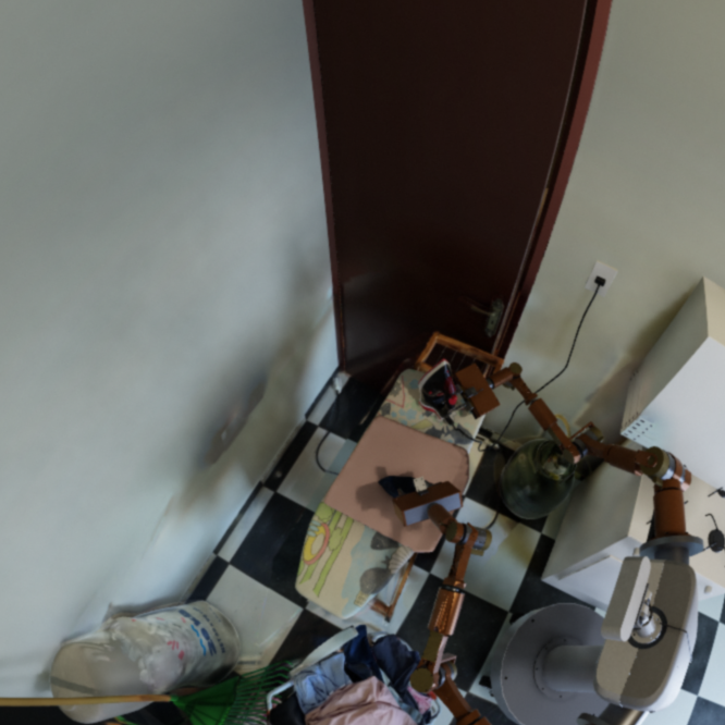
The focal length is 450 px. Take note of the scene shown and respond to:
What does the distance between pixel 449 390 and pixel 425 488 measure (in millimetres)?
333

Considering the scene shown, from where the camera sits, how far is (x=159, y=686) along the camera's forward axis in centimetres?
111.6

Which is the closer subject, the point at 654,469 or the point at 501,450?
the point at 654,469

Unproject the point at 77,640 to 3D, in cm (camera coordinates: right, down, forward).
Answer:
(-92.7, 88.7, 105.5)

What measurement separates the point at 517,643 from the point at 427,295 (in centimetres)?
136.8

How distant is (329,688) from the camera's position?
3.932ft

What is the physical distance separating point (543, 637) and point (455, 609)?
93.5 cm

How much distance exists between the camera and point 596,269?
1.302 m

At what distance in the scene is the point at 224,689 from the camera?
1303mm

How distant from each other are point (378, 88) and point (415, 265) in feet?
2.139

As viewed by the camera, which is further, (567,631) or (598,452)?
(567,631)

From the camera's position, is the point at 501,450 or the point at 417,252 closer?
the point at 417,252

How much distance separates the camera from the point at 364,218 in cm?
159.5

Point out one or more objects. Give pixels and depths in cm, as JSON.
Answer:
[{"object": "green rake", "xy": [208, 710], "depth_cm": 121.2}, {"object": "blue shirt", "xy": [327, 678], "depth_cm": 121.7}, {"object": "large plastic sack", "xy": [194, 639], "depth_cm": 134.2}, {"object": "dark brown door", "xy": [425, 245], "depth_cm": 151.9}]

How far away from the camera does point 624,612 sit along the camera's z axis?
576 mm

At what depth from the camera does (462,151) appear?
117.1 centimetres

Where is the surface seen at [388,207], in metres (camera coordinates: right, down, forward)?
(0.094, -0.533, 1.491)

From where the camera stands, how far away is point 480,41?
2.934 ft
